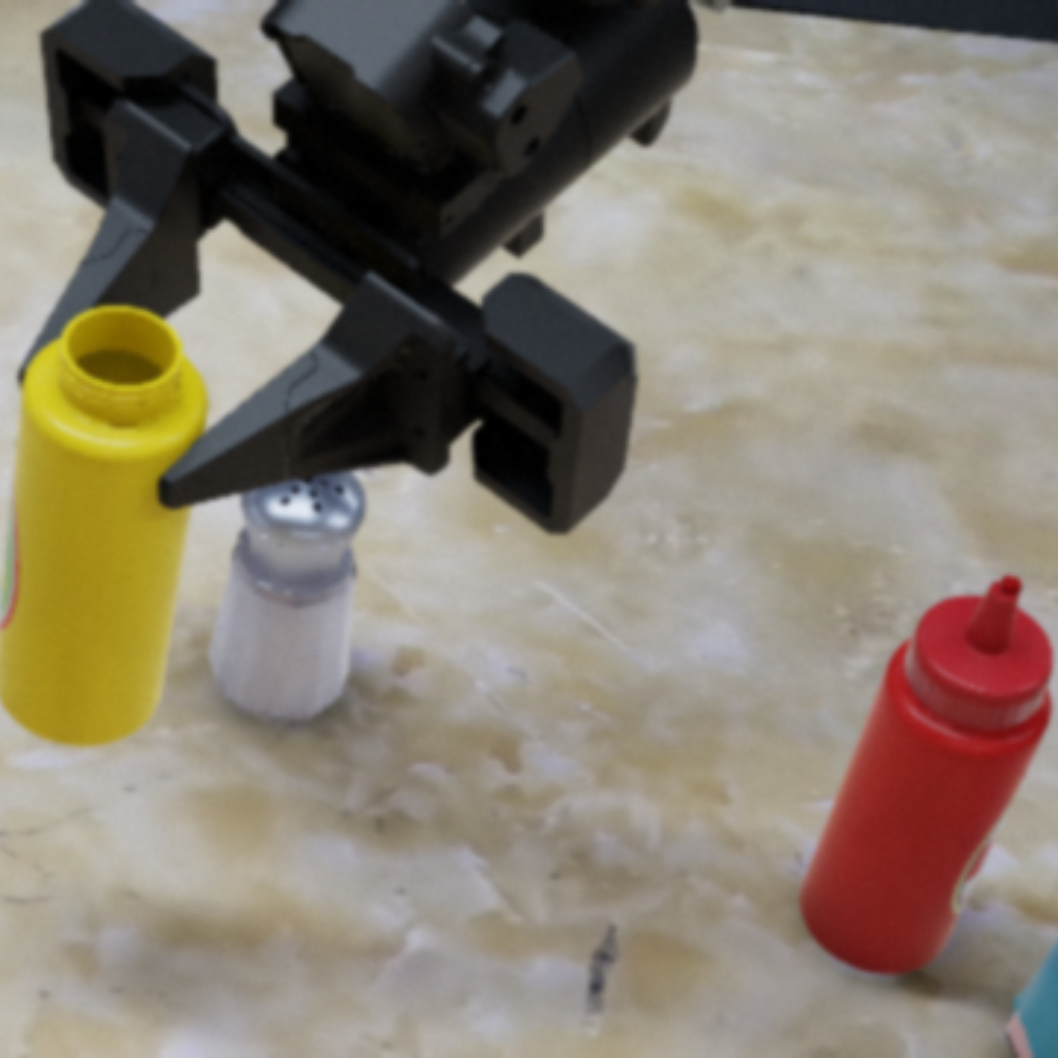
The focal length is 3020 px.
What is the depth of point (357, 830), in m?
0.941
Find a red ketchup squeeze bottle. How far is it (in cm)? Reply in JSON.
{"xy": [953, 794], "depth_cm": 84.8}
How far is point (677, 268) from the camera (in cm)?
112.0
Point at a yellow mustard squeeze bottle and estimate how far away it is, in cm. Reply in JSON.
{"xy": [107, 571], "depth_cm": 76.4}
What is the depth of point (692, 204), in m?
1.144
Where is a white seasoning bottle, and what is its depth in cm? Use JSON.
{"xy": [283, 671], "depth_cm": 94.6}
